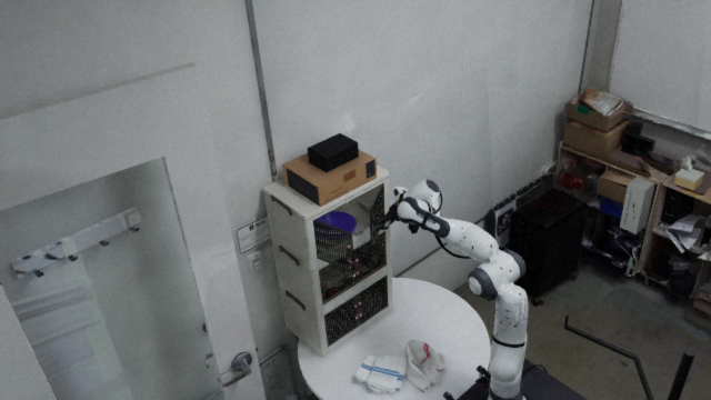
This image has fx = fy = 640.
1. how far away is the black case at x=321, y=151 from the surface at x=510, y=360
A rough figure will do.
about 1.1 m
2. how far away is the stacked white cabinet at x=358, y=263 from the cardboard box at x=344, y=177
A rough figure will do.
about 0.5 m
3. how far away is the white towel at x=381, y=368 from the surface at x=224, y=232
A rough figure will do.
about 1.0 m
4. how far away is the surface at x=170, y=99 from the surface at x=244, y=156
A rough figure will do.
about 0.7 m
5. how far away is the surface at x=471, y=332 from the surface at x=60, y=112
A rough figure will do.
about 2.1 m
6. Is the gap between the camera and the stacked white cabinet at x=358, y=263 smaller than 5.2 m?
yes
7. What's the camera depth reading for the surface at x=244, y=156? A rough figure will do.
about 2.6 m
